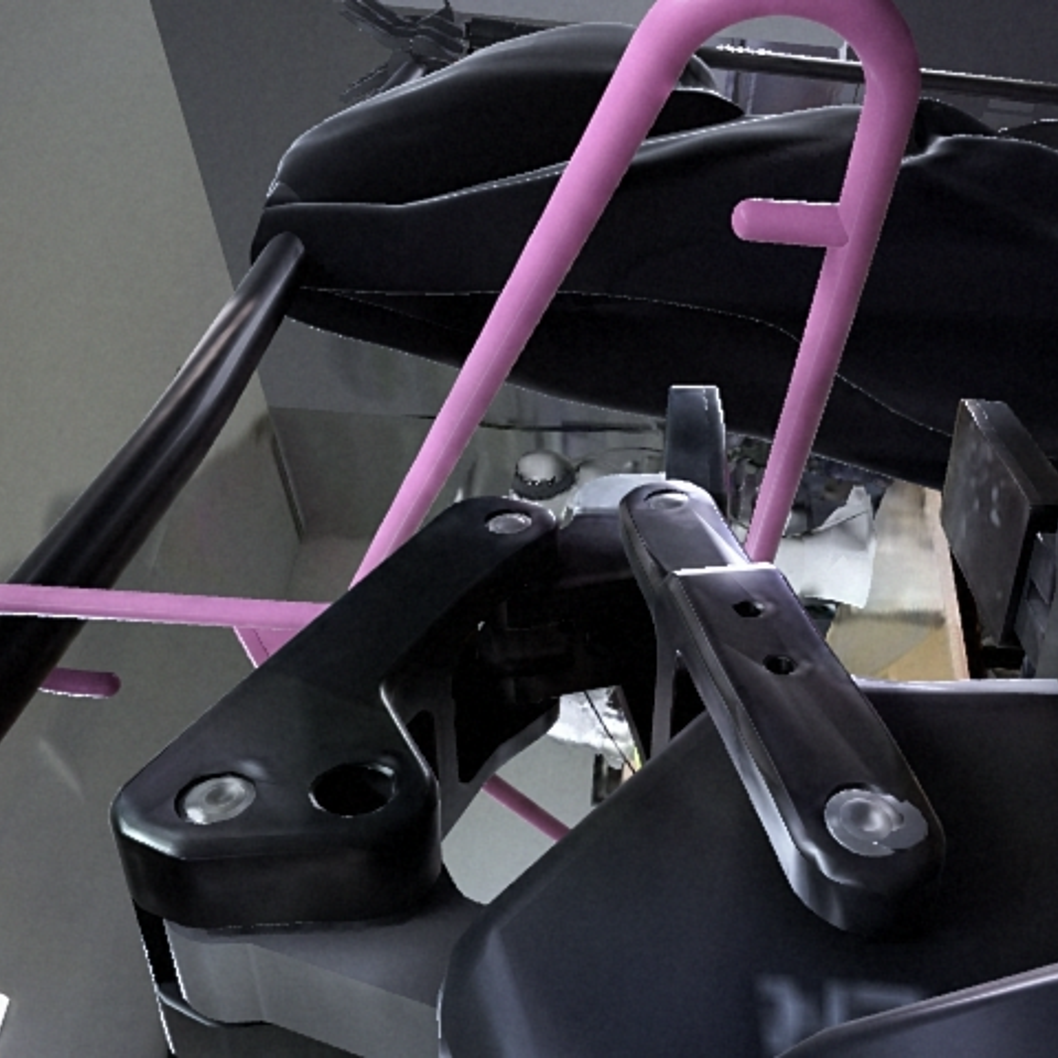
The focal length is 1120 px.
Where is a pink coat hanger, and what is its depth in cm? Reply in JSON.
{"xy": [611, 142], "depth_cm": 14.6}
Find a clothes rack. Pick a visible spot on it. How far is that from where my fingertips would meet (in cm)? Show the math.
Where the fingertips would meet: pixel (826, 451), depth ≈ 17.8 cm
Clothes rack: pixel (95, 543), depth ≈ 30.5 cm
Ahead = object depth - fingertip depth = 30.5 - 17.8 = 12.7 cm
Right of the fingertips ≈ -18.0 cm
Down from the fingertips ≈ 1.6 cm
Straight-line distance = √(ahead² + right² + down²) = √(12.7² + (-18.0)² + 1.6²) = 22.1 cm
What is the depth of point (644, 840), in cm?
8.6
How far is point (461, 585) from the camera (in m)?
0.11
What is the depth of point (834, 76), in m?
1.21
